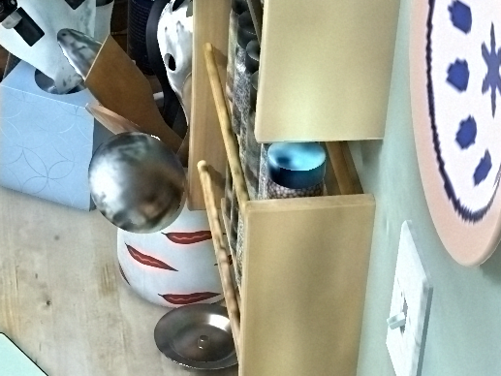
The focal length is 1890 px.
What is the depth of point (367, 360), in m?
1.435
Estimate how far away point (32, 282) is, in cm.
194.2
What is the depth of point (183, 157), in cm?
189.1
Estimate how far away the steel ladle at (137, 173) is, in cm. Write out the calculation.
Actual size ≈ 9.5 cm
Opposite edges: (137, 131), (137, 233)
Apparent size = 233 − 131 = 102 px
Distance from the camera = focal length × actual size / apparent size = 1890 × 9.5 / 102 = 176.0 cm
